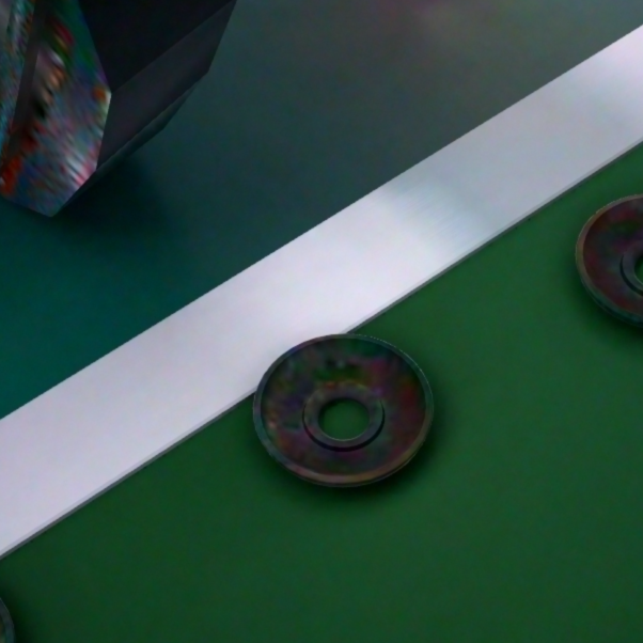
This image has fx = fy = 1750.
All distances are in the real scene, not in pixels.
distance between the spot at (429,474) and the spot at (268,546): 1.6 inches
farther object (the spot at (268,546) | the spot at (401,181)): The spot at (401,181)
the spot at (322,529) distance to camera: 15.2 inches
